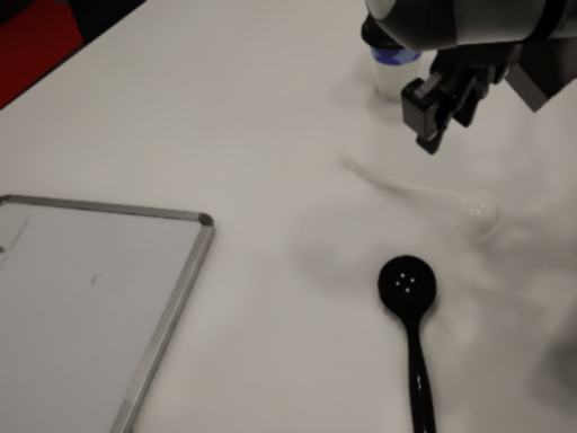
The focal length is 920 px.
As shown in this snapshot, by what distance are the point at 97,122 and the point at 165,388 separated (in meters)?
0.445

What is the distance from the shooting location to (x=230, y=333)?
919 mm

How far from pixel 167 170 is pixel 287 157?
147 mm

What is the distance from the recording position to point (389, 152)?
1078 millimetres

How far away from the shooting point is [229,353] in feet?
2.957

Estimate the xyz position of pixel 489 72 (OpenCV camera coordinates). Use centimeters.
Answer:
(17.1, -12.2, 77.8)

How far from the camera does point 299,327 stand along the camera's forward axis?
91.2cm

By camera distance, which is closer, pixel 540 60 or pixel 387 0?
pixel 387 0

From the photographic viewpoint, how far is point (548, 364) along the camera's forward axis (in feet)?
2.767

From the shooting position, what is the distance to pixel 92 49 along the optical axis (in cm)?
131.9

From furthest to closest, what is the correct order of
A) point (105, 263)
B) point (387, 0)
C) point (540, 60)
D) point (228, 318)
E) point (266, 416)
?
point (105, 263), point (228, 318), point (266, 416), point (540, 60), point (387, 0)

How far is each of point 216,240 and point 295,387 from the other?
21.9 centimetres

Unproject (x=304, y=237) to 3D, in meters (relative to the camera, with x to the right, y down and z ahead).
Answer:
(0.018, 0.023, 0.999)

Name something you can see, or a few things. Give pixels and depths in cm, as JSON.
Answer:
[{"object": "black spoon", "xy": [410, 284], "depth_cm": 92.7}, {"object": "translucent spoon", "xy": [486, 209], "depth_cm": 93.2}]

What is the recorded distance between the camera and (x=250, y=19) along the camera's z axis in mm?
1318

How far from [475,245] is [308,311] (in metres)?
0.190

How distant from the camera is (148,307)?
0.942 meters

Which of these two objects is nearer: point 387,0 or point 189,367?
point 387,0
